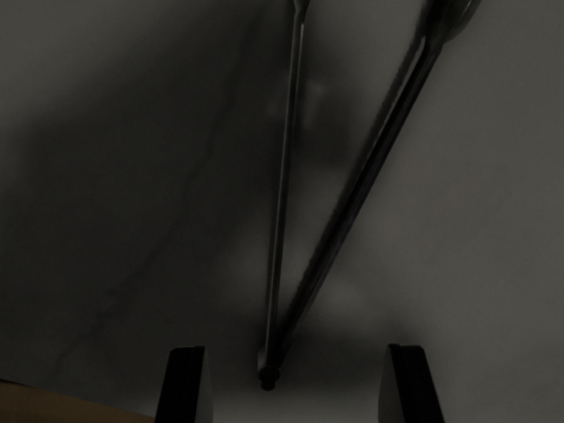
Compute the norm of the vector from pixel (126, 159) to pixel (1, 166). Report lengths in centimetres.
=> 5.8cm.
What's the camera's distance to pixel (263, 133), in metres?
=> 0.249m.
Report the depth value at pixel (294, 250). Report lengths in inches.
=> 10.6in.
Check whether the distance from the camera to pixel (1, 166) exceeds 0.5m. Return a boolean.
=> False
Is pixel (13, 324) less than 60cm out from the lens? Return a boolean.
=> True
